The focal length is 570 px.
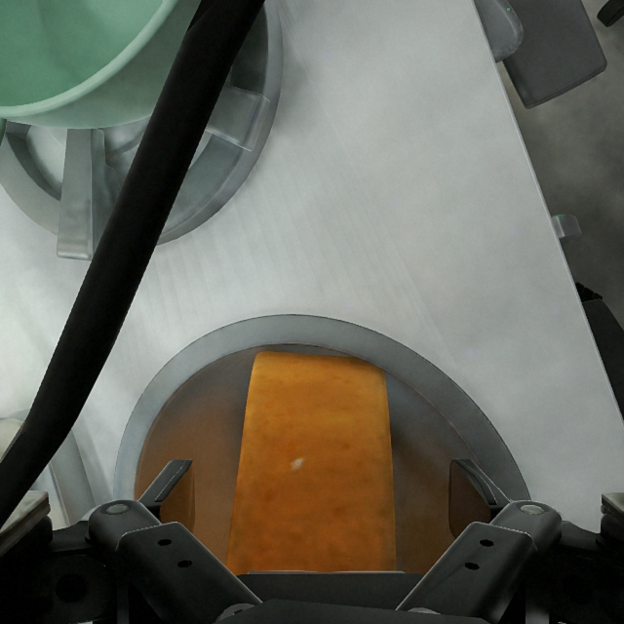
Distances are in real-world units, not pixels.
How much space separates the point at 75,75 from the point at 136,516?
0.481 feet

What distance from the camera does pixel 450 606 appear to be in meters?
0.08

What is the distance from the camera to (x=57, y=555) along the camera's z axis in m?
0.12

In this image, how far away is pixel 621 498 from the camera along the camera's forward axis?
0.395 feet

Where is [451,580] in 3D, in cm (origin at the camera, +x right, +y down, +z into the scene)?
(2.1, 4.1, 8.7)

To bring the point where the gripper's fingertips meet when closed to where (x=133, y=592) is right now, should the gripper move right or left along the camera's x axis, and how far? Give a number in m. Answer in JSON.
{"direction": "left", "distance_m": 0.034}

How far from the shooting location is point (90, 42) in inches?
7.36

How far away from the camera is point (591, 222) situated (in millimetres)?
954

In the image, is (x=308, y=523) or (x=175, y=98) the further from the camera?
(x=308, y=523)

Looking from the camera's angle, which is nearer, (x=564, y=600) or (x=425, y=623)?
(x=425, y=623)

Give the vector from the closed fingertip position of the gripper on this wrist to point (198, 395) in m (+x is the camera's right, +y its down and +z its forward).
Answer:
(-0.050, -0.017, 0.059)

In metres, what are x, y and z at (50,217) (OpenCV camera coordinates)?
(-0.102, -0.037, 0.221)

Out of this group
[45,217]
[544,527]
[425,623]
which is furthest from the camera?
[45,217]

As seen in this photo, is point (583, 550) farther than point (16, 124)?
No

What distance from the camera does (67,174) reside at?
0.20m

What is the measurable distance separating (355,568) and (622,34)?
1.06 metres

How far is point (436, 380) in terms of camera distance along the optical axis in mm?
185

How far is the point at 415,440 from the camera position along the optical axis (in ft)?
0.82

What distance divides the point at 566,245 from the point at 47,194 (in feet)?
3.03

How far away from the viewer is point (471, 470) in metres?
0.15

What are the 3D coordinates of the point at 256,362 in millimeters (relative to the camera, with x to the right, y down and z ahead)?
(-19, 17, 195)

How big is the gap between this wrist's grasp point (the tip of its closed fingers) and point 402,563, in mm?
103

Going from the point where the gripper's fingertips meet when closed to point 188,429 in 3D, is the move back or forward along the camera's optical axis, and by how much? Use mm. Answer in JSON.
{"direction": "forward", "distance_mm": 69}

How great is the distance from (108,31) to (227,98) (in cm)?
4.6

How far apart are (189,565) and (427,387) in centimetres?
11.1

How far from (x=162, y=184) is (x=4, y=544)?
0.08 meters

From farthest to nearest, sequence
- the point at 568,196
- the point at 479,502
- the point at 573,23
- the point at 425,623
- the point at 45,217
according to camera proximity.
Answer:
the point at 568,196 > the point at 573,23 > the point at 45,217 > the point at 479,502 > the point at 425,623
